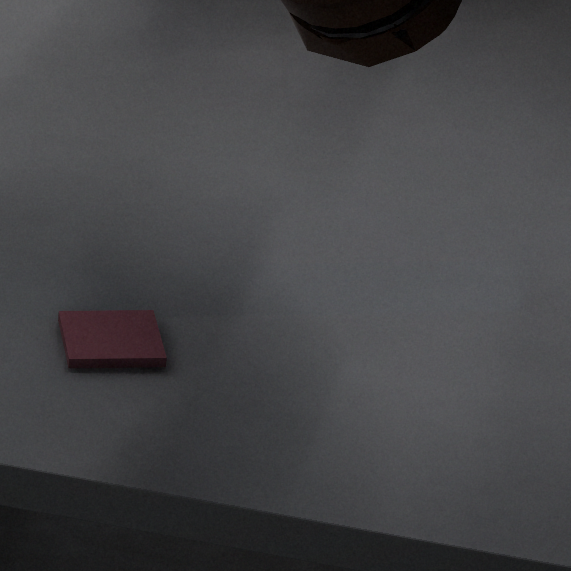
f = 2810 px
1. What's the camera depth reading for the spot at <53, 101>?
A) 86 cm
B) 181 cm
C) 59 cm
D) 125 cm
B) 181 cm
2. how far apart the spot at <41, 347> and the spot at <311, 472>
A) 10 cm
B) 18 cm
B) 18 cm
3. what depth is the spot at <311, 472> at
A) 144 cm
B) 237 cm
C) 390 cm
A) 144 cm
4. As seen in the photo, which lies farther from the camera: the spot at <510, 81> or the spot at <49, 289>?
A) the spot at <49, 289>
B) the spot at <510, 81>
B) the spot at <510, 81>
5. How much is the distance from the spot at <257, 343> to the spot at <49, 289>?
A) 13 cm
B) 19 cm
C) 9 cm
A) 13 cm
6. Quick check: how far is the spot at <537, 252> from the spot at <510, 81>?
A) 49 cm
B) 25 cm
B) 25 cm
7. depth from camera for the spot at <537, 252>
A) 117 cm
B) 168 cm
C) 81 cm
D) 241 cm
B) 168 cm
